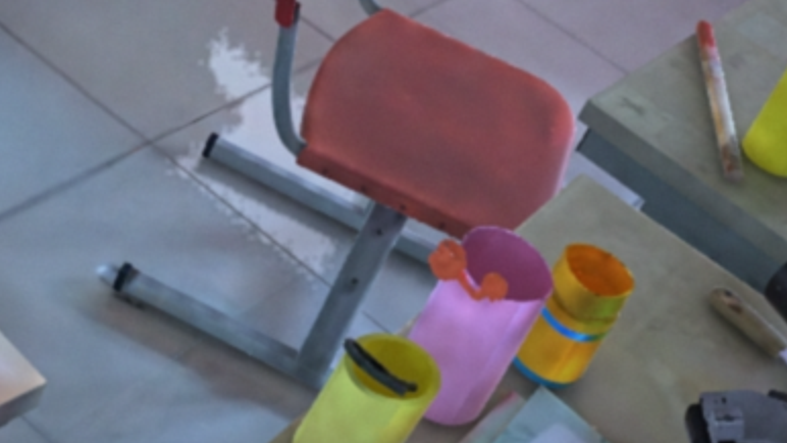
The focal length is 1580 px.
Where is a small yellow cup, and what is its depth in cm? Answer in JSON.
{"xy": [363, 376], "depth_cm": 115.5}
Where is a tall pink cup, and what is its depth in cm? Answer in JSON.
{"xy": [471, 325], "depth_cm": 118.1}
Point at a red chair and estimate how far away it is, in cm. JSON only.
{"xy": [394, 80], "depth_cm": 225.2}
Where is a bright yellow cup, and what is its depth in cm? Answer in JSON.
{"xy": [779, 139], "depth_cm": 173.3}
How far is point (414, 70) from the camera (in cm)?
229.4
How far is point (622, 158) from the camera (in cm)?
174.2
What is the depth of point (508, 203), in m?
2.090
